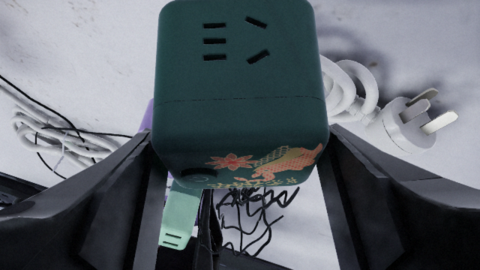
The left/right gap between the gripper fingers and the black power adapter cable at 82,131 measures 16.1 cm to the left.
To be level with the black power adapter cable at 82,131, the gripper must still advance 14.1 cm.
Measured left/right from the fingertips, the white power strip cable at 22,105 sits 23.5 cm to the left.
The along-axis distance from the fingertips to the white power strip cable at 22,105 works out to 17.9 cm.
